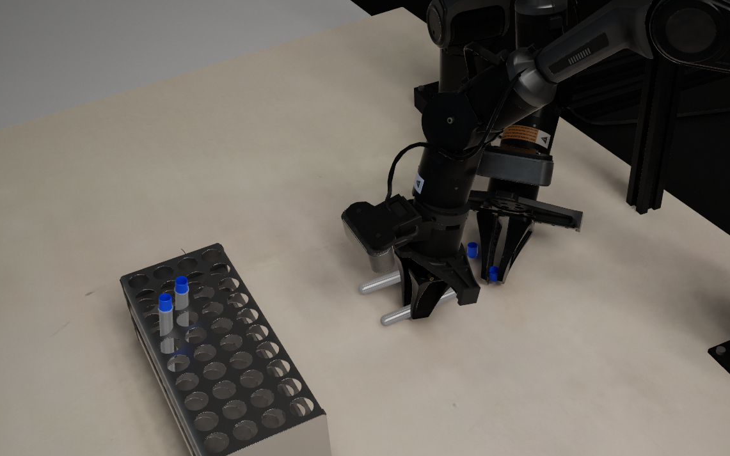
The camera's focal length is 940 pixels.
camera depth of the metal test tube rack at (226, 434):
0.80 m
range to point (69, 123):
1.37 m
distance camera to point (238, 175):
1.25 m
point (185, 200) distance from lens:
1.21 m
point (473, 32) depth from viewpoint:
1.21 m
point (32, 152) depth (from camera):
1.32 m
